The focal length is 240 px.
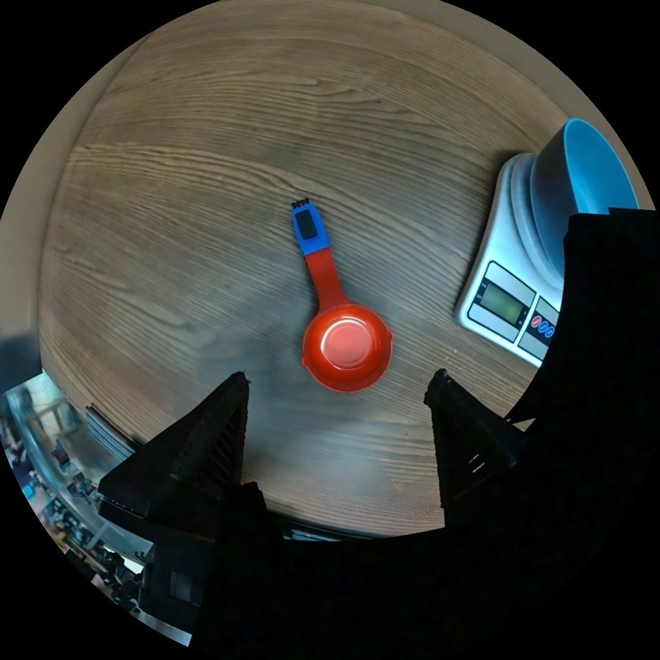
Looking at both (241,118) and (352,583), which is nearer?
(352,583)

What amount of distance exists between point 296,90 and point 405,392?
0.32 metres

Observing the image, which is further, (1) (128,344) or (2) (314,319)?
(1) (128,344)

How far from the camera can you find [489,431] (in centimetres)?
6.2

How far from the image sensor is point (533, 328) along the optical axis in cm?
17.7

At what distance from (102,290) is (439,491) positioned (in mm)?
495

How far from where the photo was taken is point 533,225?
0.459 ft

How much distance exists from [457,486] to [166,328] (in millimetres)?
263

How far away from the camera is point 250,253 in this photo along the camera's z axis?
0.19 m

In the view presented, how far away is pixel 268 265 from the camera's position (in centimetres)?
19.1

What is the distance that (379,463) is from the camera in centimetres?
22.8

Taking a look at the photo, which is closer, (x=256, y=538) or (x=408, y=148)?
(x=256, y=538)

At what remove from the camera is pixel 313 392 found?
0.696 ft

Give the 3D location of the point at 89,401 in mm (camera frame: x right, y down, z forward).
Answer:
(-381, 113, 230)

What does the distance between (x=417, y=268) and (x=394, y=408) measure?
0.427 feet

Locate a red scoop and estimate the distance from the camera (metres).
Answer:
(354, 344), 0.198 metres

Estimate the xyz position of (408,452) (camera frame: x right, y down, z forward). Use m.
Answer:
(0.084, 0.131, 0.225)

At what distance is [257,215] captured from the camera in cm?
18.3
